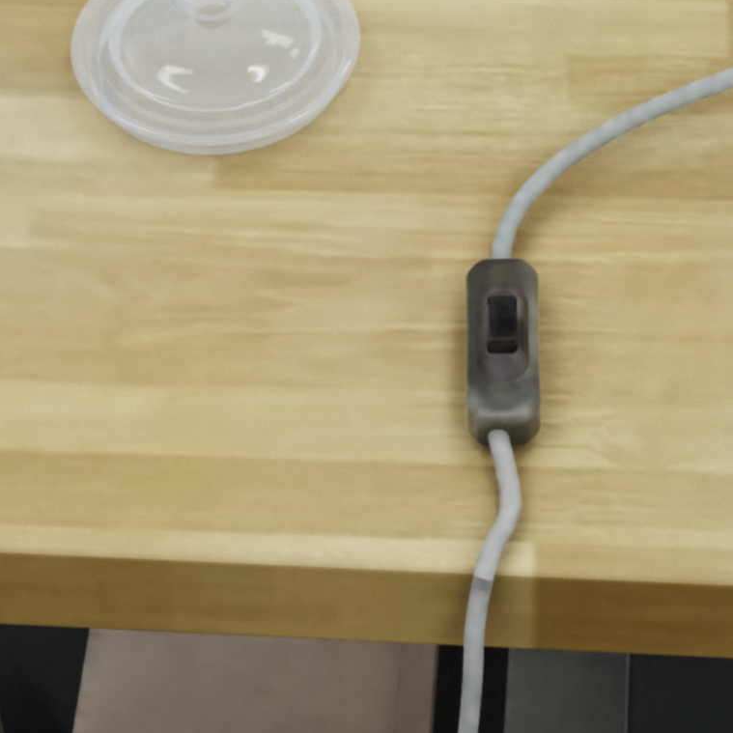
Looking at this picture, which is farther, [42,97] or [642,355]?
[42,97]

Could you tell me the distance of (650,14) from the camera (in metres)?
0.992

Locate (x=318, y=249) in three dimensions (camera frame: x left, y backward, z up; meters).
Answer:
(0.015, -0.930, 0.036)

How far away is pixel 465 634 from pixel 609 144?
18.6cm

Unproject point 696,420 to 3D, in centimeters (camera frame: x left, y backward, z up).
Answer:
(-9.7, -88.2, -1.6)

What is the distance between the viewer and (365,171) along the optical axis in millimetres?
951

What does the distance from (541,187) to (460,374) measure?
0.070 m

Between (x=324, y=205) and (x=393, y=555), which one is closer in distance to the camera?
(x=393, y=555)

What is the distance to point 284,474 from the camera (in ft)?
2.868

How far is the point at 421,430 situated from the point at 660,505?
0.074 m

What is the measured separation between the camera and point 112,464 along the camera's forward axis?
87.9cm

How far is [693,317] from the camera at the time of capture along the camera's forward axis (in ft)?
2.978

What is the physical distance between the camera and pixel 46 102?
975mm

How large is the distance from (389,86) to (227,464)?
0.528 feet

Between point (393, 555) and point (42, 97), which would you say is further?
point (42, 97)

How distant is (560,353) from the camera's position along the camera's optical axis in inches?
35.44

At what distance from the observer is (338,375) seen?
0.898 m
